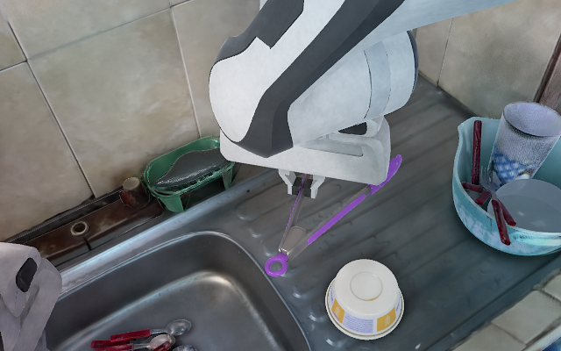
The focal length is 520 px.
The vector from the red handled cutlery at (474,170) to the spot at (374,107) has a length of 462 millimetres.
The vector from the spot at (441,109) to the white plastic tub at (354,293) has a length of 463 millimetres.
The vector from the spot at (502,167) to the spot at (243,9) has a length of 468 millimetres.
